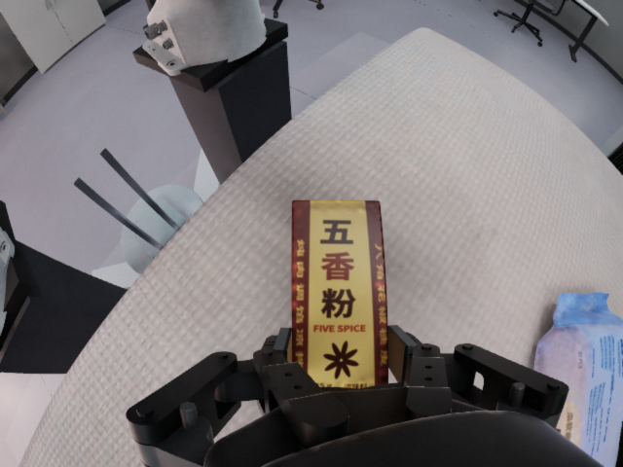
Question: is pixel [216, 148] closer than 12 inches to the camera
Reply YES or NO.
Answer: NO.

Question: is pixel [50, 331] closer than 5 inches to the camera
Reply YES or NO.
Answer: NO.

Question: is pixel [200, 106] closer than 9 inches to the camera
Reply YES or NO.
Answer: NO.

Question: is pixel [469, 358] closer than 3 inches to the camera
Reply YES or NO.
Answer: NO.

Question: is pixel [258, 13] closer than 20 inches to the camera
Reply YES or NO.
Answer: YES.

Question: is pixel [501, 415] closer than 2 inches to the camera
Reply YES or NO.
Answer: YES.

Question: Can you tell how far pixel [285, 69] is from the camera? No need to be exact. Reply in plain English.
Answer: The camera is 16 inches from pixel [285, 69].

